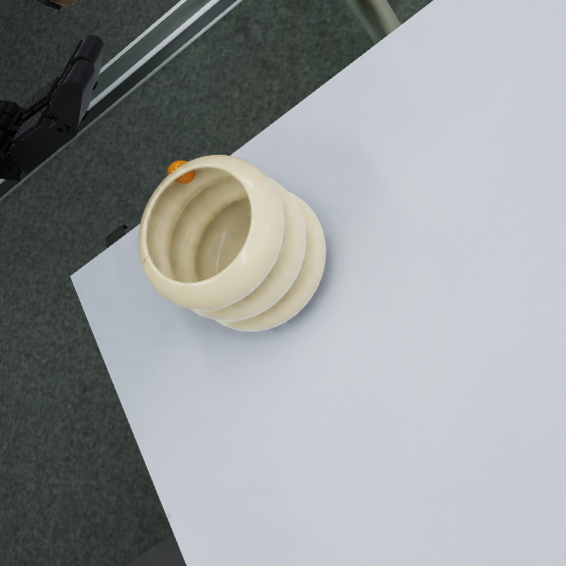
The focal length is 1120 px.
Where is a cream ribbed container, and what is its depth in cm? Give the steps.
Location: (254, 235)
Endpoints: (148, 201), (318, 286)
Size in the image = √((318 - 148)² + (286 - 201)²) = 190 px
Physical size ≈ 12.9 cm
Distance from the camera = focal length · physical size / size in the image = 1120 · 12.9 / 190 = 76.0 cm
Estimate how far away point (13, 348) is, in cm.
176.1
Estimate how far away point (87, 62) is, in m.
0.657
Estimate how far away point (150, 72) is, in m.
1.744
